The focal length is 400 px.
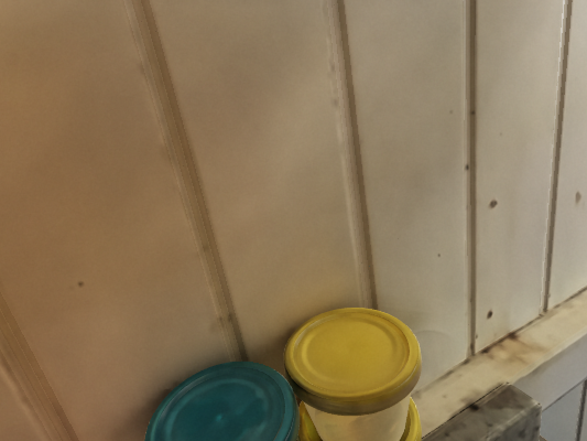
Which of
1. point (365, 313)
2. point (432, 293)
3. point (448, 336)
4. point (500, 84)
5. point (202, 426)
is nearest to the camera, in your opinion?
point (202, 426)

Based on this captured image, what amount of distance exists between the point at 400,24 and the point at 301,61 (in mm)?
72

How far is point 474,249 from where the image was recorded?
334 millimetres

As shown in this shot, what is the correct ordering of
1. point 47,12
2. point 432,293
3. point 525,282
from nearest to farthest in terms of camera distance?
point 47,12 → point 432,293 → point 525,282

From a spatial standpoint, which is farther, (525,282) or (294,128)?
(525,282)

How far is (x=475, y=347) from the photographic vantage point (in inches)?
14.70

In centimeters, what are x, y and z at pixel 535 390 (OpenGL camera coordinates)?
(22.2, -15.6, -37.2)

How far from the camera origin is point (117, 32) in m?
0.17

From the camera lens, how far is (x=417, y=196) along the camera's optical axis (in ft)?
0.94

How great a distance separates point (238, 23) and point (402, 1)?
0.347 feet

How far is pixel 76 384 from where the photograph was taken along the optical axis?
0.21 meters

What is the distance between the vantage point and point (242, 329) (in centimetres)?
24.8

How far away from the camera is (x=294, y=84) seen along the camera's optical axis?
22.1 cm

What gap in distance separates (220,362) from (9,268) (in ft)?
0.42

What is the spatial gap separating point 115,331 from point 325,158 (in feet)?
0.51

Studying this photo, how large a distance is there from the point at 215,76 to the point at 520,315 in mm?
365

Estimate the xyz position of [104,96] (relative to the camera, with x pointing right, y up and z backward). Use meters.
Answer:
(-0.086, 0.056, -0.179)

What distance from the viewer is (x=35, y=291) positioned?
18.6 cm

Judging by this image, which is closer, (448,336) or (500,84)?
(500,84)

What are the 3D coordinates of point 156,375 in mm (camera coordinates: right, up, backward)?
(-79, -90, -228)

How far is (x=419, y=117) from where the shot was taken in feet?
0.88

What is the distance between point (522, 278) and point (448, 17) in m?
0.25

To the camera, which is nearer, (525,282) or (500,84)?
(500,84)
